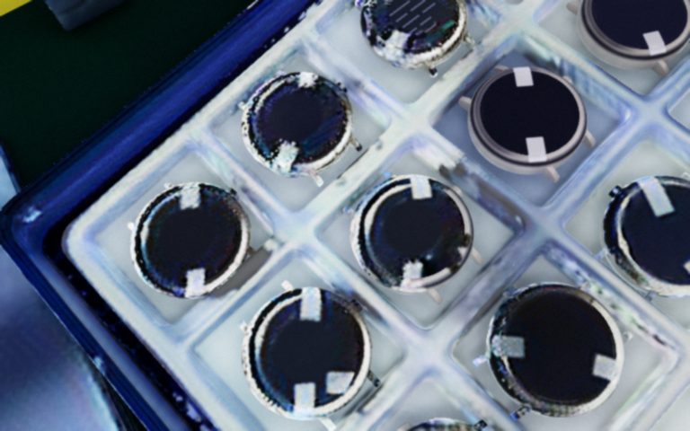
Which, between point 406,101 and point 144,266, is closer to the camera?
point 144,266

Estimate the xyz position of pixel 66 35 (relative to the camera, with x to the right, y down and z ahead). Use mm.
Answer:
(-150, -97, 335)

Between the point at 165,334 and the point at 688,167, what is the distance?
0.204 meters

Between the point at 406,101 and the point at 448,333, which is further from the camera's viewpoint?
the point at 406,101

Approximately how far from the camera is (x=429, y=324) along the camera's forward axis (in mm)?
224

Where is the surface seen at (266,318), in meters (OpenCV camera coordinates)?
(-0.027, 0.036, 0.216)

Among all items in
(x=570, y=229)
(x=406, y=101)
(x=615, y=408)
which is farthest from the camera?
(x=406, y=101)

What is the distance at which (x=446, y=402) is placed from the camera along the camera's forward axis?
8.43 inches

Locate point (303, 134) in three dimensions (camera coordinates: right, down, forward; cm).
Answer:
(-1.6, -3.2, 24.1)

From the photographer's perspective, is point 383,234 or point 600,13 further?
point 600,13

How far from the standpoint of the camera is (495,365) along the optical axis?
0.207 meters

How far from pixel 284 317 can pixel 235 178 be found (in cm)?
5.9

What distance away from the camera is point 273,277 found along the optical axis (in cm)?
23.4

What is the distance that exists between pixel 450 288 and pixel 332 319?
46 millimetres

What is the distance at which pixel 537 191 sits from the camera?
0.240 m

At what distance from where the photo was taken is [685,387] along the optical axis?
202 millimetres

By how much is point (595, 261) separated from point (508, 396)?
0.184 ft

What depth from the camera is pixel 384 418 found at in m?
0.212

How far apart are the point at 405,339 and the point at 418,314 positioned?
0.050 feet

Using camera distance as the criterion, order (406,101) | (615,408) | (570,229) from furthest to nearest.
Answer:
(406,101)
(570,229)
(615,408)

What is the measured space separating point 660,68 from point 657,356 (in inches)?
4.47

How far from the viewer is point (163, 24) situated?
33.4 cm

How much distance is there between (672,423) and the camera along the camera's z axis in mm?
207
